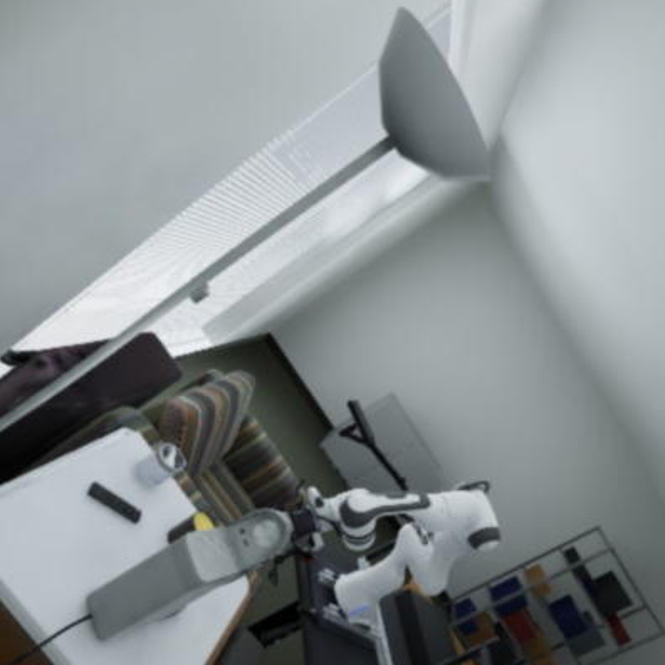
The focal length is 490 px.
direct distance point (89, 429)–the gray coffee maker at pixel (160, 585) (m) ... 0.79
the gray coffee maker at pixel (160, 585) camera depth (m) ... 0.98
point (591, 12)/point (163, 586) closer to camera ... point (163, 586)
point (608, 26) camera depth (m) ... 1.42
